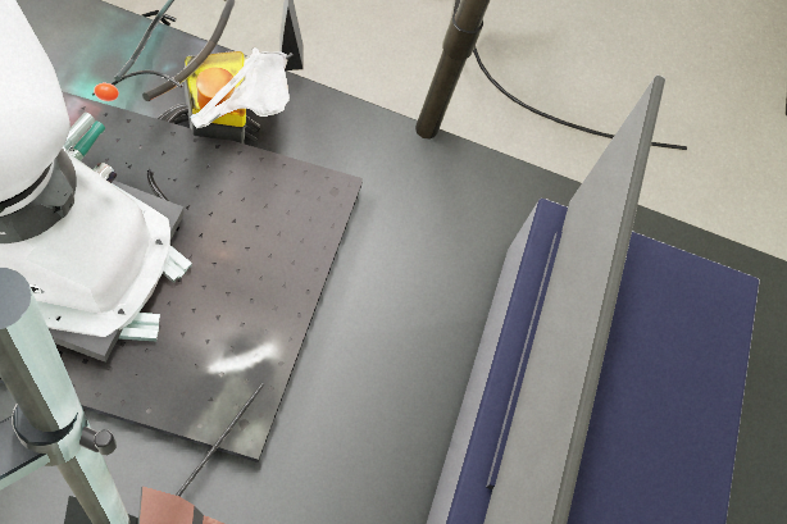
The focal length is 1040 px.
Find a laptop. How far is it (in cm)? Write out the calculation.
Location: (594, 434)
Opposite edges: (487, 320), (743, 396)
Apparent size = sqrt((743 - 487)^2 + (396 - 320)^2) = 267 px
Real size: about 26.4 cm
Depth = focal length * real size / apparent size = 1040 * 26.4 / 267 = 102.8 cm
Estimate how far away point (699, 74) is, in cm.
244.7
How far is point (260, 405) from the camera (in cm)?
101.5
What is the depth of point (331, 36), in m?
2.257
